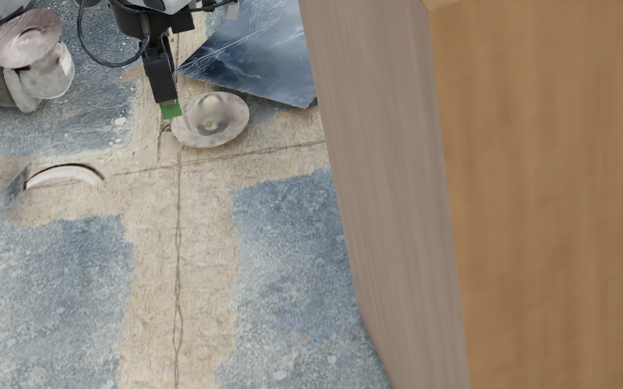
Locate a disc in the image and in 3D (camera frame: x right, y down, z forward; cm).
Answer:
[225,109], at (-10.9, -10.8, 180.1)

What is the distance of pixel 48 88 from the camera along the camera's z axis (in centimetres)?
181.9

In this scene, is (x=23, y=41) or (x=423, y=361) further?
(x=23, y=41)

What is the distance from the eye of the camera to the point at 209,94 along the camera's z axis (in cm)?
181.7

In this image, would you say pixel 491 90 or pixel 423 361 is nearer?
pixel 491 90

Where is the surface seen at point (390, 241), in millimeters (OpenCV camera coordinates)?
(65, 39, 1170)

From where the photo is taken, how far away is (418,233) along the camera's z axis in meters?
1.032

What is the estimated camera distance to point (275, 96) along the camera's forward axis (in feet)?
5.889

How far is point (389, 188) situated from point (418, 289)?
8.6cm

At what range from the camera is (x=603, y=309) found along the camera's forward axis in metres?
1.010

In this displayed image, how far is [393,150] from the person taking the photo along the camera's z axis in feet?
3.351

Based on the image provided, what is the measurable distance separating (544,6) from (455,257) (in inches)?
7.70

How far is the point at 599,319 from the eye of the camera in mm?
1016

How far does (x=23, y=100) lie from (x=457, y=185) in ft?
3.518

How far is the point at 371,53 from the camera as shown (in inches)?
38.53

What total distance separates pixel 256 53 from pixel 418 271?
0.843 m

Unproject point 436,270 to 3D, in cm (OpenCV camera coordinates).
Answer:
(8.9, 5.4, 100.6)

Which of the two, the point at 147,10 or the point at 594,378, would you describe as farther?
the point at 147,10
